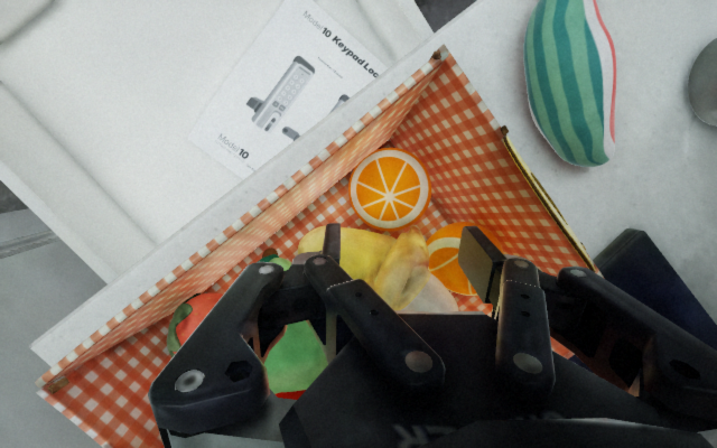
Operator: Depth reading at the watermelon toy at x=555, y=31?
1: 21.5 centimetres
2: 6.0 centimetres
3: 40.8 centimetres
4: 11.3 centimetres
Robot: 1
Operator: I need the width of the plush orange at x=396, y=199.
1: 1.3 centimetres
2: 2.7 centimetres
3: 0.6 centimetres
4: 5.5 centimetres
Robot: 4
Operator: How far from the watermelon toy at x=555, y=31 is the plush orange at x=396, y=199?
1: 7.5 centimetres
2: 15.0 centimetres
Robot: 2
